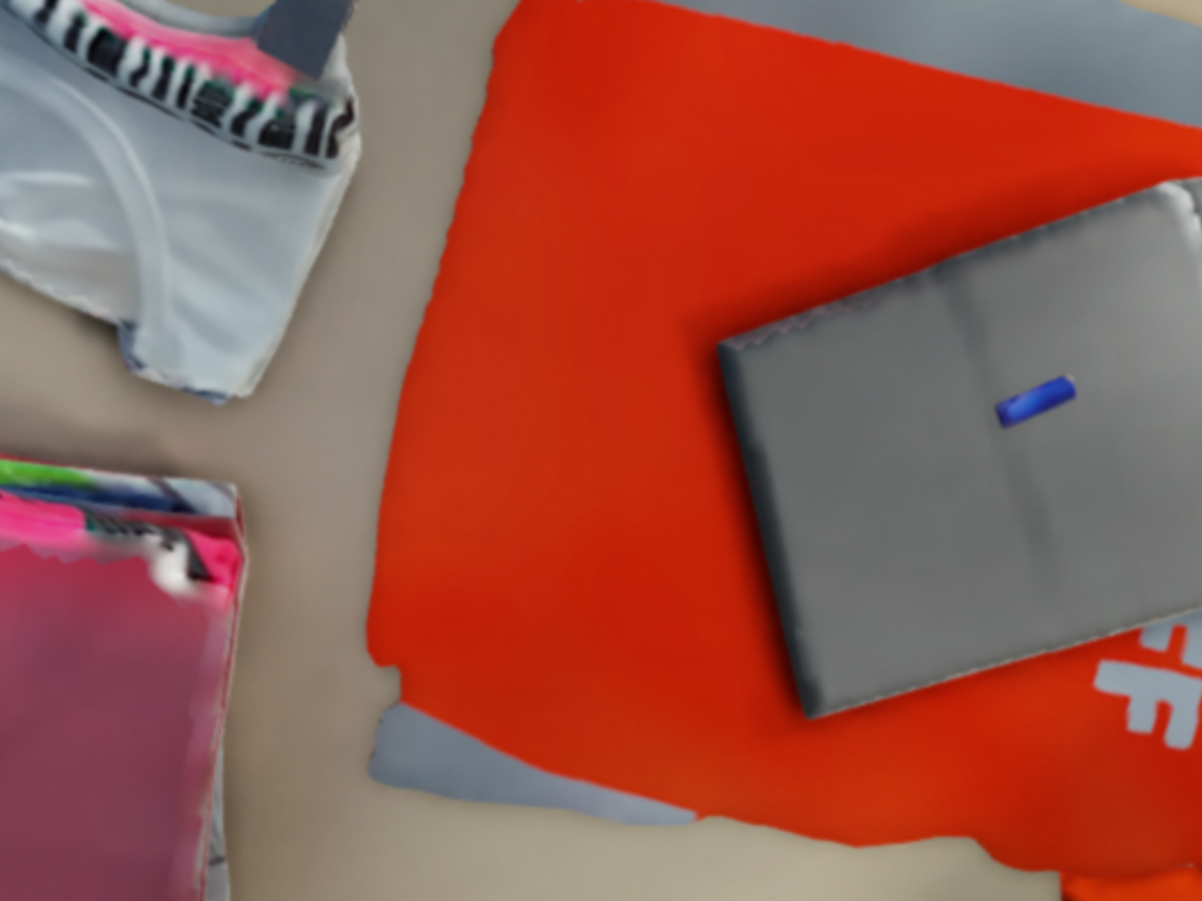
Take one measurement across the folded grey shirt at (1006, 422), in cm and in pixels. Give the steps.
Physical span ≈ 19.1 cm
Opposite edges: (959, 255), (1070, 648)
Apparent span = sqrt((1070 - 959)^2 + (648 - 255)^2) = 408 px
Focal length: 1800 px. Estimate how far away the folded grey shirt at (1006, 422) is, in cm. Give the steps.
Distance from the camera = focal length * physical span / apparent span = 1800 * 19.1 / 408 = 84.3 cm
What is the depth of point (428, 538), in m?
0.83
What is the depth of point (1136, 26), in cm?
83.1
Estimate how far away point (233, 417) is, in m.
0.82
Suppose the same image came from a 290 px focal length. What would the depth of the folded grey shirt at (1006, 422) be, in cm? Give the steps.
Distance from the camera = focal length * physical span / apparent span = 290 * 19.1 / 408 = 13.6 cm
